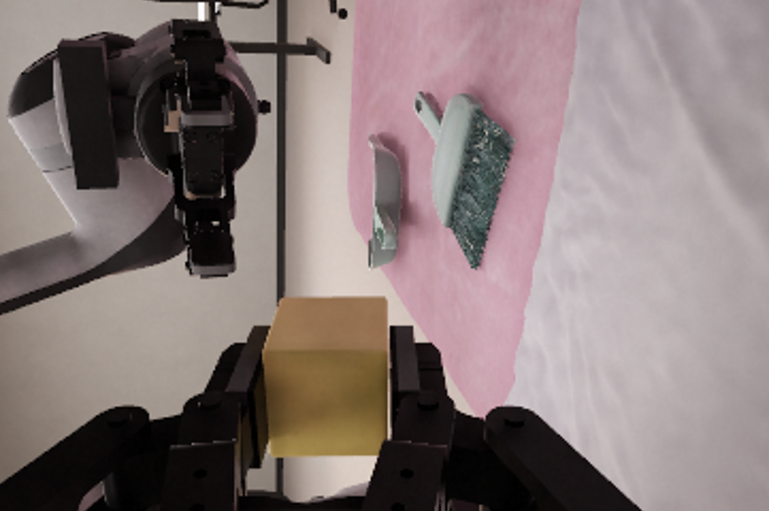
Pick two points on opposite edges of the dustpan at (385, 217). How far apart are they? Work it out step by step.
Real size ≈ 12.7 cm
Edges: (385, 149), (385, 264)
Size in the image = 264 - 149 = 115 px
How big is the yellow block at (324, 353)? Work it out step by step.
Real size ≈ 4.4 cm
Edges: (324, 295), (324, 455)
Size in the image = 455 - 295 = 160 px
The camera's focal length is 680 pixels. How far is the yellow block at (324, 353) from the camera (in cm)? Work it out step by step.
Depth = focal length × real size / size in the image = 680 × 4.4 / 160 = 18.7 cm
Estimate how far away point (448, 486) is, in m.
0.149
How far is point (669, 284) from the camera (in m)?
0.340
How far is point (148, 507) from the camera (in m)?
0.148
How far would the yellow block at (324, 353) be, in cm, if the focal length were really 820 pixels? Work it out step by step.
Depth = focal length × real size / size in the image = 820 × 4.4 / 160 = 22.6 cm
